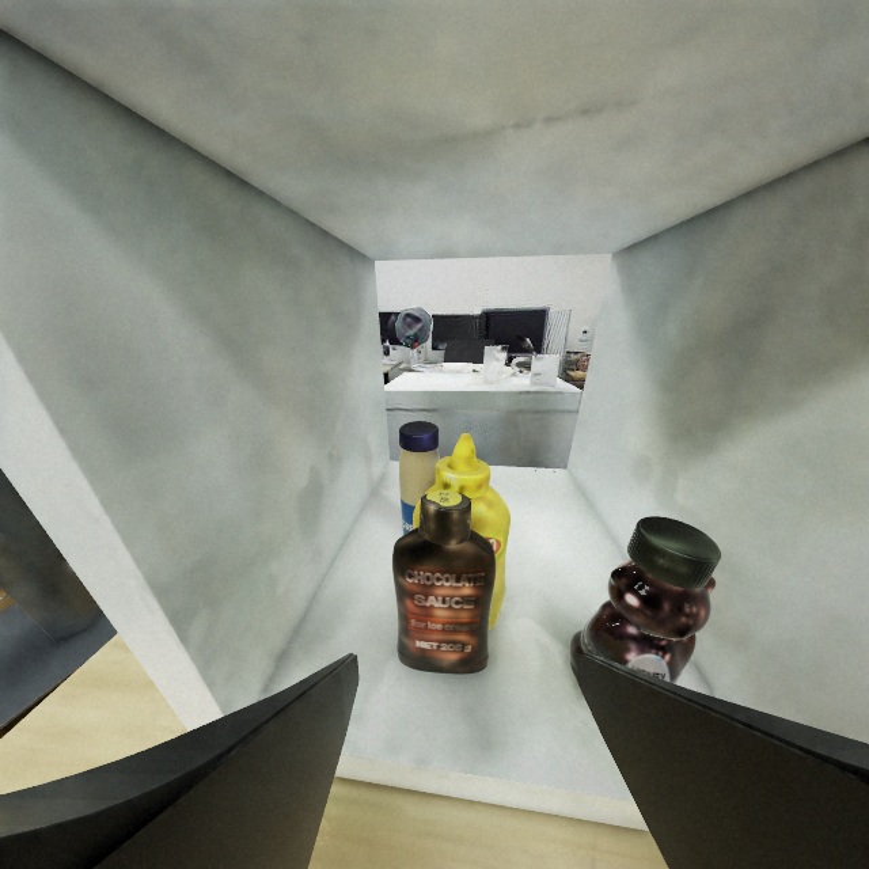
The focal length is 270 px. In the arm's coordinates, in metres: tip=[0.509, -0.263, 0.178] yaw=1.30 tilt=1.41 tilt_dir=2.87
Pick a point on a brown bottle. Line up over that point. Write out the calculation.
Brown bottle: pixel (456, 576)
Going straight down, the gripper lands at: (454, 851)
Gap right in the image: about 0.003 m
Gap up in the image: about 0.068 m
Image right, in the arm's axes = (cos(yaw), sin(yaw)) = (cos(1.30), sin(1.30)) = (0.267, 0.964)
Image up, in the arm's axes = (-sin(yaw), cos(yaw)) = (-0.964, 0.267)
Move = gap right * image right + gap up * image up = 0.003 * (0.267, 0.964) + 0.068 * (-0.964, 0.267) = (-0.065, 0.021) m
Goal = tip + move = (0.509, -0.263) + (-0.065, 0.021) = (0.444, -0.242) m
Length of the move = sqrt((-0.065)^2 + 0.021^2) = 0.068 m
Lined up already (within 0.02 m)? 0.068 >= 0.02, so no
